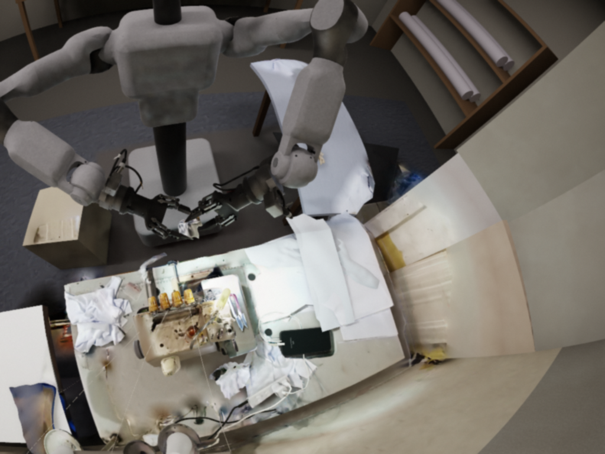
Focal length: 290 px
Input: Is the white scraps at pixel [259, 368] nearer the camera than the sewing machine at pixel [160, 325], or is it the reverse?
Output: Of the white scraps at pixel [259, 368] and the sewing machine at pixel [160, 325], the camera is closer to the sewing machine.
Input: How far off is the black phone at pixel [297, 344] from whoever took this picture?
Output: Along the camera's viewing axis, the black phone at pixel [297, 344] is 83.4 cm out.
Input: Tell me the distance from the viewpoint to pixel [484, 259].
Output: Pixel [484, 259] is at a depth of 75.8 cm.
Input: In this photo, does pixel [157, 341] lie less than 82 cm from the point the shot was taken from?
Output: Yes.
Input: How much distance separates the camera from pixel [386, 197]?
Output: In this image, the depth of pixel [386, 197] is roughly 212.6 cm.
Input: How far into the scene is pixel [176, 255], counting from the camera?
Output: In this image, the depth of pixel [176, 255] is roughly 148.3 cm.
